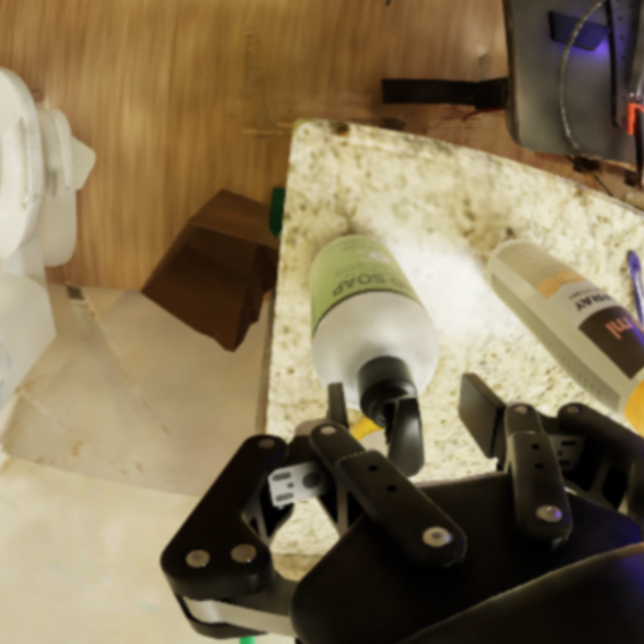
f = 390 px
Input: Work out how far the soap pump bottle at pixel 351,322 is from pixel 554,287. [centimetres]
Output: Approximately 13.5cm.
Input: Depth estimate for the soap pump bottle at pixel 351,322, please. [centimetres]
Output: 17.5cm or so.
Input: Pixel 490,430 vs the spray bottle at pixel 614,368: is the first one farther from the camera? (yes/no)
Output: No
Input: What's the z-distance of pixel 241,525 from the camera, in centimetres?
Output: It's roughly 7.6cm from the lens.
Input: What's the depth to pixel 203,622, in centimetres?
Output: The depth is 6.6cm.
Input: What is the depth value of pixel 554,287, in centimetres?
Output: Close to 20.7cm.
